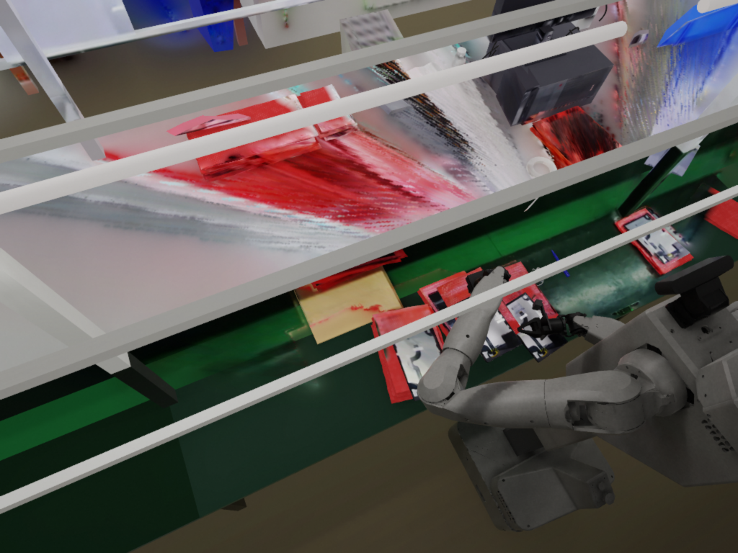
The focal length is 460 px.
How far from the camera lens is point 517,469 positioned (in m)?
1.902

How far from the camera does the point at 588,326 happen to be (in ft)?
5.337

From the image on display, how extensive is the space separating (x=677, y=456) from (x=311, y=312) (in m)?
1.191

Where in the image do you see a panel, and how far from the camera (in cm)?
(663, 249), 197.4 cm

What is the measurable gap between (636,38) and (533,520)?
6.425 ft

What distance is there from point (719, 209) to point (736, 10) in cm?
81.7

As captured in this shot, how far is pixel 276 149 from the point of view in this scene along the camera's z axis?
147.6 centimetres

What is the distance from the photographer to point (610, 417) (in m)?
1.006

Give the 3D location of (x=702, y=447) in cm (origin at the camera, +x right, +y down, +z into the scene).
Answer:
(73.7, 37.8, 102.3)

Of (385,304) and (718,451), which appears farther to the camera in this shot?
(385,304)

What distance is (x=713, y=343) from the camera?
3.285 ft

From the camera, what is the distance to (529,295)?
5.970 feet

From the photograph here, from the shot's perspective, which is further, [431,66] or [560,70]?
[431,66]

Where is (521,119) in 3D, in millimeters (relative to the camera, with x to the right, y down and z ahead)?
(535, -551, 1626)

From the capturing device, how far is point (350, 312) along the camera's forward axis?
1764mm

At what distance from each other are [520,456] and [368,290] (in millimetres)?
1030

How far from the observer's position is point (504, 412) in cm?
111.3

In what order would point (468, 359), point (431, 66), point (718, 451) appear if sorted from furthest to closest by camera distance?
point (431, 66), point (468, 359), point (718, 451)
